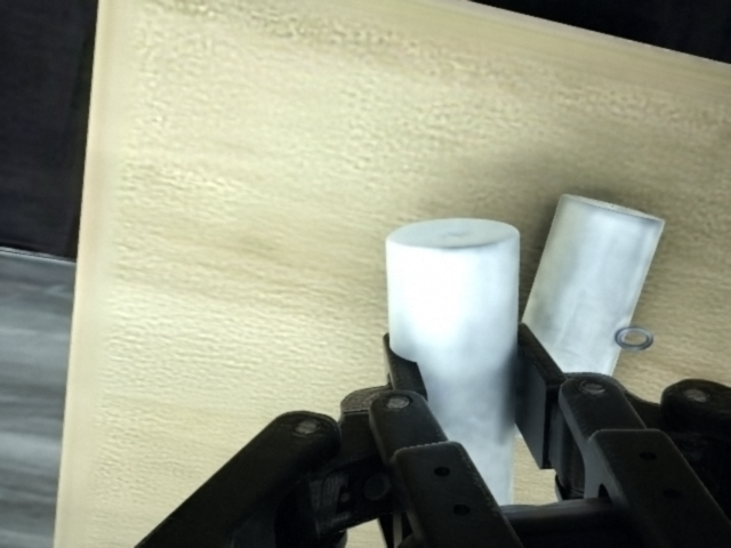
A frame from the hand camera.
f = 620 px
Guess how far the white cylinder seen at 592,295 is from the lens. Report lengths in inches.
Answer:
7.4 inches
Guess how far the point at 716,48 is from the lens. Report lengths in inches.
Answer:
41.0 inches
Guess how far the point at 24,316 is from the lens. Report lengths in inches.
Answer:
43.1 inches
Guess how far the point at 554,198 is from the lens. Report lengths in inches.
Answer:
8.3 inches
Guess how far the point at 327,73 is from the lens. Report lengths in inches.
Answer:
7.7 inches
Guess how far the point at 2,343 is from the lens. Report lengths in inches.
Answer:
43.5 inches
